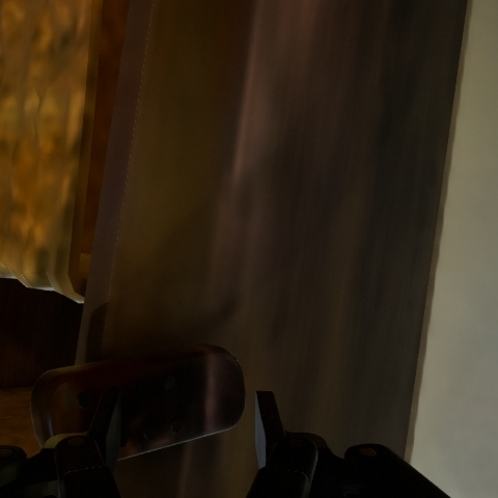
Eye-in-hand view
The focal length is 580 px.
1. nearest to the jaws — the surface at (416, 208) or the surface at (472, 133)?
The surface at (416, 208).
